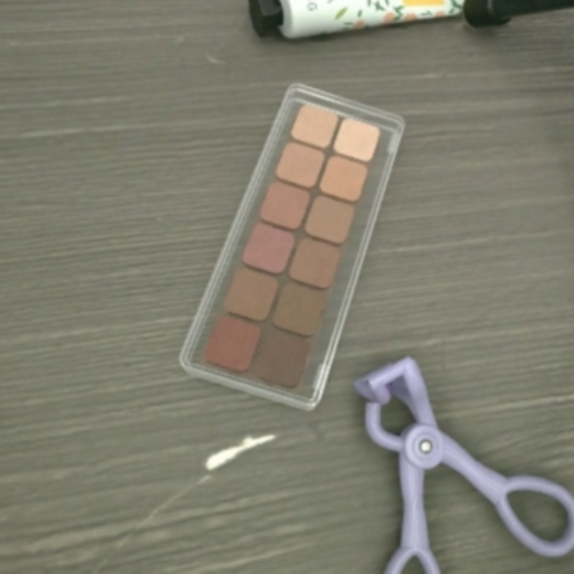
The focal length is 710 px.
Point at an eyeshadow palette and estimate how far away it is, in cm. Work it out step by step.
Location: (282, 226)
Endpoints: (245, 391), (337, 96)
Span in pixels = sqrt((337 - 245)^2 + (391 - 96)^2) = 309 px
Physical span ≈ 12.7 cm
Depth = focal length * physical span / span in pixels = 710 * 12.7 / 309 = 29.2 cm
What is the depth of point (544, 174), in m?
0.32
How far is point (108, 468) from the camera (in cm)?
24.1
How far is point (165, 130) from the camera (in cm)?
29.6
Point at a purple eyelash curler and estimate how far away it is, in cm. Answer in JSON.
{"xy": [424, 451], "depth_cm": 24.4}
